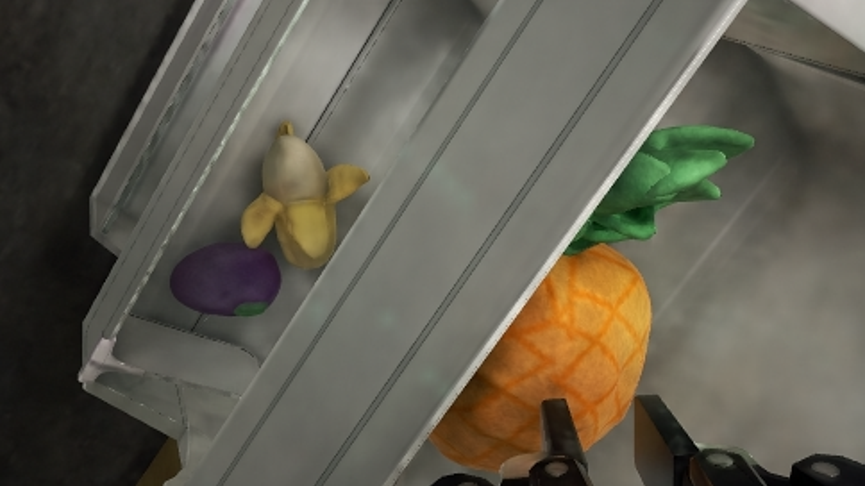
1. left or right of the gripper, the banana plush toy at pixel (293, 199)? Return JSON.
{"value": "left"}
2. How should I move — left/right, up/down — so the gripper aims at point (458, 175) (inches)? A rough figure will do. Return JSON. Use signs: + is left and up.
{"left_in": 2, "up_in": 3}
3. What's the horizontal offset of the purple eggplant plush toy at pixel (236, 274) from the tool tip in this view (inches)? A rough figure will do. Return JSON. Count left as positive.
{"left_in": 9}
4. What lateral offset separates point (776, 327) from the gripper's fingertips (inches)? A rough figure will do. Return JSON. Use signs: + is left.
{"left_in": -4}
